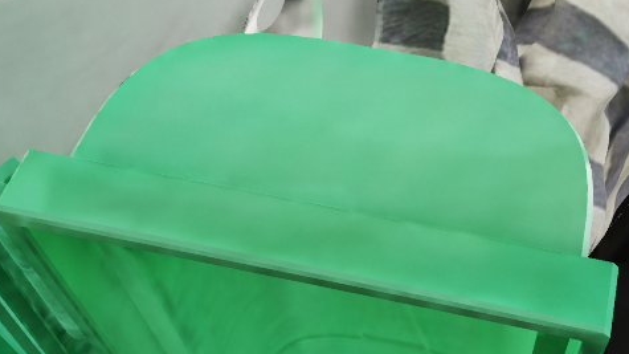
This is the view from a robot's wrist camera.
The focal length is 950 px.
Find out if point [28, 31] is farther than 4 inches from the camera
Yes.
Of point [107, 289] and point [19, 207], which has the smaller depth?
point [19, 207]
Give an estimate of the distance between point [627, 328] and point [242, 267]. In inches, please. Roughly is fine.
16
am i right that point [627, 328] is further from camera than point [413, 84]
Yes.
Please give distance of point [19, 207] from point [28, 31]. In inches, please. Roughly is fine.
4
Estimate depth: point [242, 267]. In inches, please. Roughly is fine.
4
